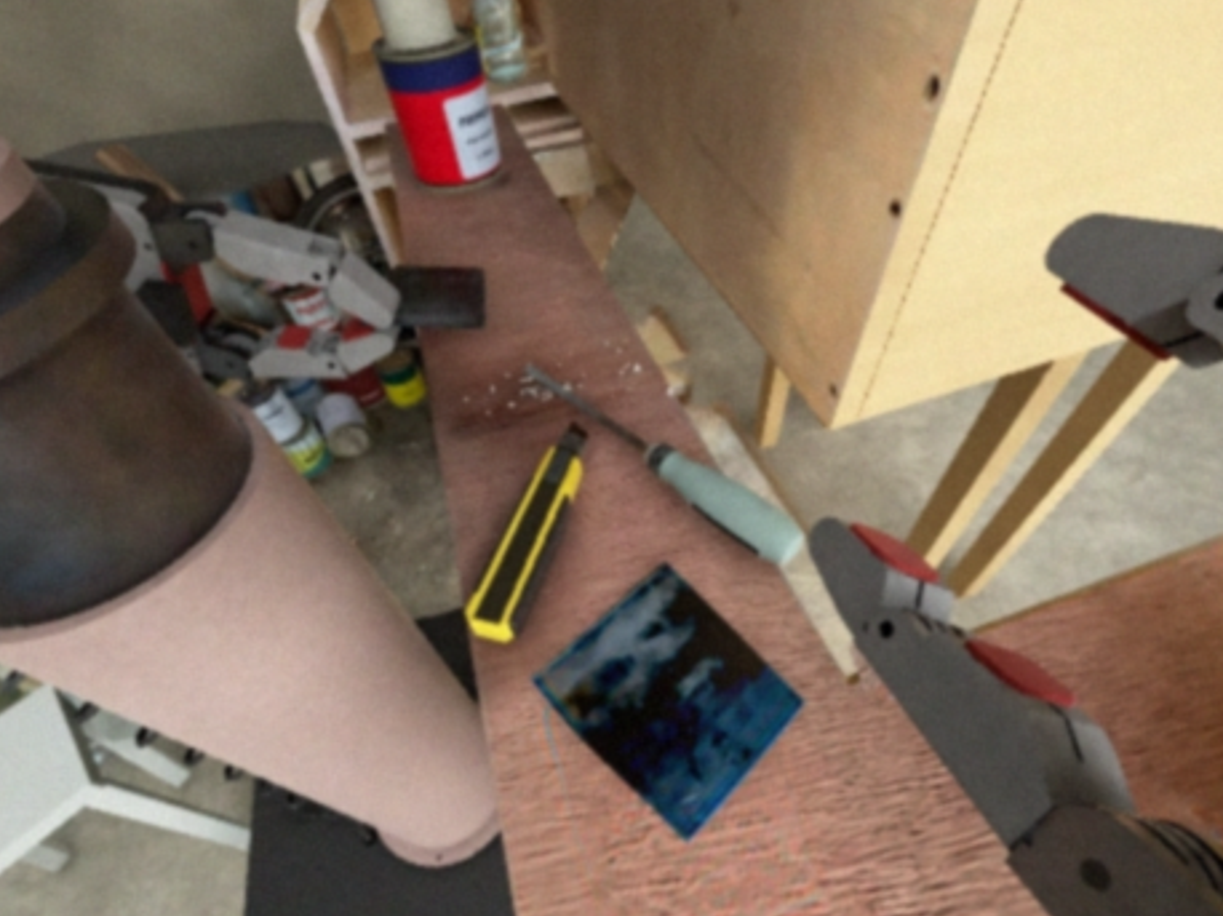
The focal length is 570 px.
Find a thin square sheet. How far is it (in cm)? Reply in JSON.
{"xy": [650, 676], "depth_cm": 27.6}
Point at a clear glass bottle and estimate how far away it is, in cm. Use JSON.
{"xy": [487, 4], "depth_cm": 82.4}
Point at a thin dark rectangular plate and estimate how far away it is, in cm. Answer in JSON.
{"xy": [425, 287], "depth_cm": 50.0}
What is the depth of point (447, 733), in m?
0.531
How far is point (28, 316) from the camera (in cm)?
17.9
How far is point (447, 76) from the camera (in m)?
0.562
